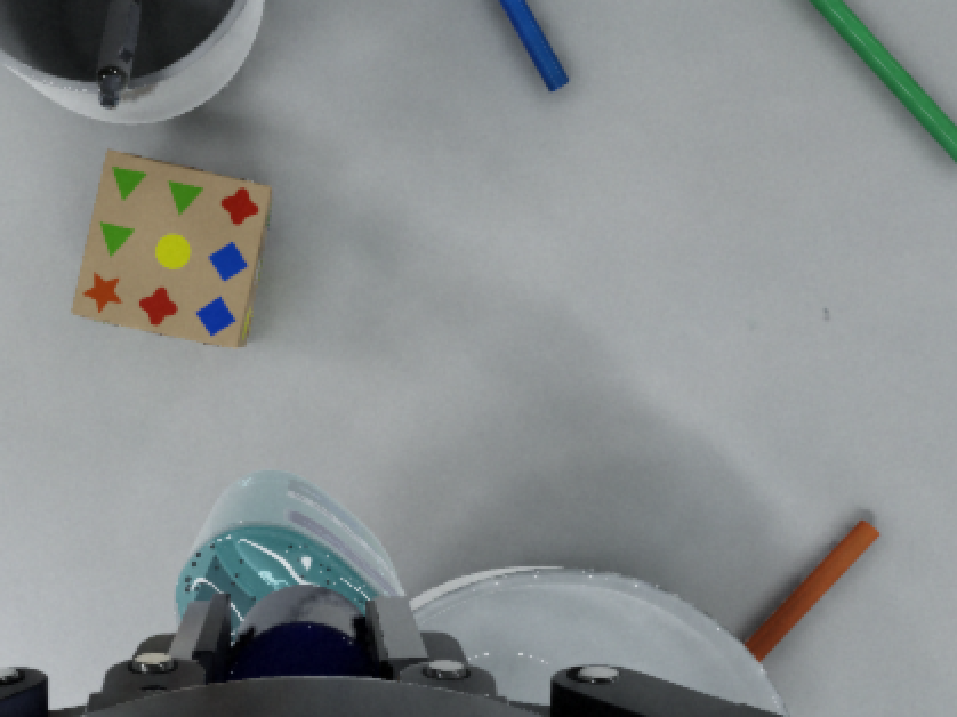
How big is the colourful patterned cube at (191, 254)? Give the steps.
True size ≈ 5.4 cm
Edge pixels: (89, 232), (260, 269)
Size in pixels = sqrt((260 - 89)^2 + (269 - 232)^2) = 175 px
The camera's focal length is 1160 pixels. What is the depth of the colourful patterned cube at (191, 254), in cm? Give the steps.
Distance = focal length * true size / size in pixels = 1160 * 5.4 / 175 = 35.8 cm
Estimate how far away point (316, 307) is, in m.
0.418
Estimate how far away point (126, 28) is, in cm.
31.7
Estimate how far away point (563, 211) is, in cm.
41.9
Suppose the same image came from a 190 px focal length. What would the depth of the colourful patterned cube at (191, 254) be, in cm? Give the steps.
Distance = focal length * true size / size in pixels = 190 * 5.4 / 175 = 5.9 cm
